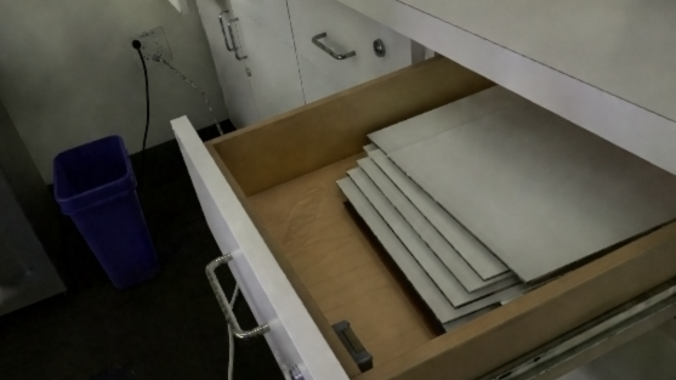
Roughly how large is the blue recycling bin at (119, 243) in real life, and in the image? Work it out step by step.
Real span ~ 42.2 cm
Edge pixels: (81, 145), (128, 286)
Span in pixels = sqrt((128 - 81)**2 + (286 - 145)**2) = 149 px
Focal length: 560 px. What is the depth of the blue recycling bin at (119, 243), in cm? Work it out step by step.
Distance = focal length * real span / span in pixels = 560 * 42.2 / 149 = 158.6 cm
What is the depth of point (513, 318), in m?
0.36
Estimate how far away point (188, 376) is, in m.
1.36
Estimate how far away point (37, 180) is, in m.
1.77
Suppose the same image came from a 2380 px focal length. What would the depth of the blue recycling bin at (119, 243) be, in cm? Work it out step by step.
Distance = focal length * real span / span in pixels = 2380 * 42.2 / 149 = 674.1 cm
